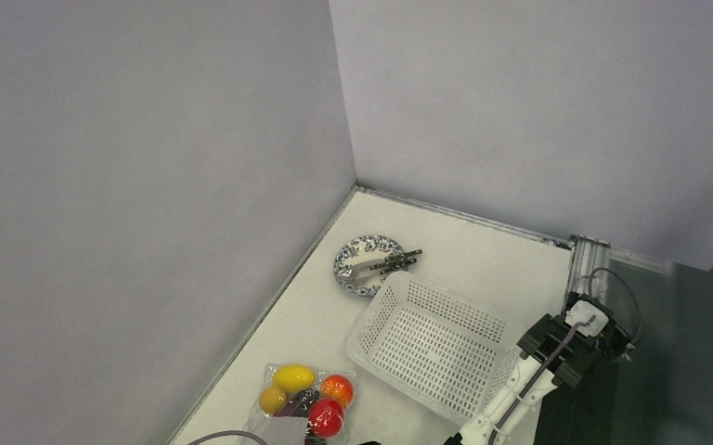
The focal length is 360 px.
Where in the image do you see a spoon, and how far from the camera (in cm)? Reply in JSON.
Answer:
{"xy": [351, 275], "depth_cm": 106.7}

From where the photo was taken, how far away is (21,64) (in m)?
0.445

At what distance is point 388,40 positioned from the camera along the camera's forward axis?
3.007ft

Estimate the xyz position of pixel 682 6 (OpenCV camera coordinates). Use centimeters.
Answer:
(56.1, -37.1, 62.3)

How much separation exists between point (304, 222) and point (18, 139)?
2.388 feet

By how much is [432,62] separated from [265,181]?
51.2 cm

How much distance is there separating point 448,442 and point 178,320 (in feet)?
1.934

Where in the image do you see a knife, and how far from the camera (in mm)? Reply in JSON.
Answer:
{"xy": [408, 253], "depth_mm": 1068}

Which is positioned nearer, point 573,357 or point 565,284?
point 573,357

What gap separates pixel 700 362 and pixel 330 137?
1.069 m

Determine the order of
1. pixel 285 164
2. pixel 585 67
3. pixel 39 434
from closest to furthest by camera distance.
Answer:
1. pixel 39 434
2. pixel 585 67
3. pixel 285 164

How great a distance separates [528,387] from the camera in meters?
0.528

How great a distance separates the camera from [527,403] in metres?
0.532

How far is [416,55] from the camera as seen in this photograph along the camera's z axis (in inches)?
35.84

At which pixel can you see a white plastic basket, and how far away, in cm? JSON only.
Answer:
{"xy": [401, 298], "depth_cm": 98.4}

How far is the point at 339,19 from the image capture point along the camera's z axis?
36.92 inches

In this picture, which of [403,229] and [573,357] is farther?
[403,229]

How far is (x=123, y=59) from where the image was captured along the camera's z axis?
1.782 feet

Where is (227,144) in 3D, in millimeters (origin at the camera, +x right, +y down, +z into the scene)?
(-271, -166, 764)

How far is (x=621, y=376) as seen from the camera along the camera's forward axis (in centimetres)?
80.8
